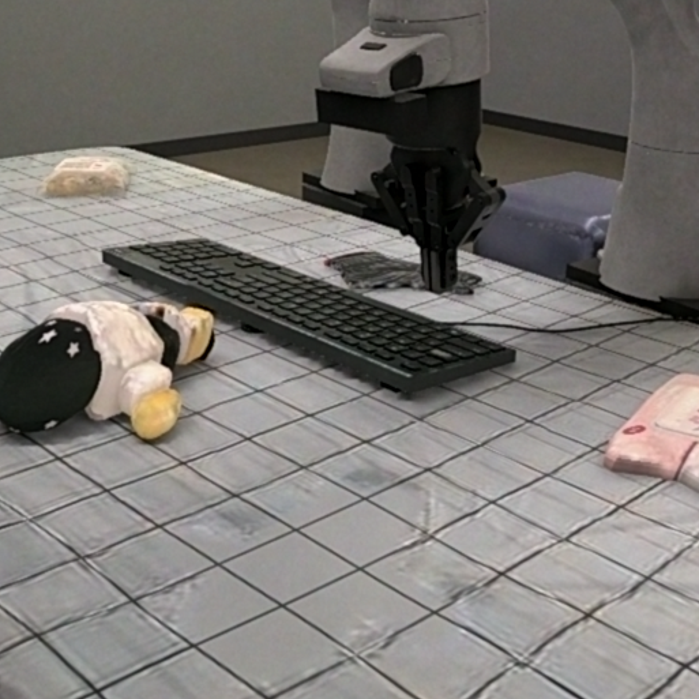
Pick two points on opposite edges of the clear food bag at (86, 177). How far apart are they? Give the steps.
True size ~ 10.4 cm
Endpoints: (48, 177), (130, 177)
Size in pixels = 130 - 48 = 82 px
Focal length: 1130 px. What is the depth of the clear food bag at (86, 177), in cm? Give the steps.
Distance from the camera = focal length * true size / size in pixels = 1130 * 10.4 / 82 = 143.3 cm
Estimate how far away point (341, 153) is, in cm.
145.2
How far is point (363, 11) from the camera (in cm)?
137.6
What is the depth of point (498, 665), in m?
0.561
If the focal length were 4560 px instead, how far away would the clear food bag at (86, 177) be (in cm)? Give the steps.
Distance from the camera = focal length * true size / size in pixels = 4560 * 10.4 / 82 = 578.3 cm
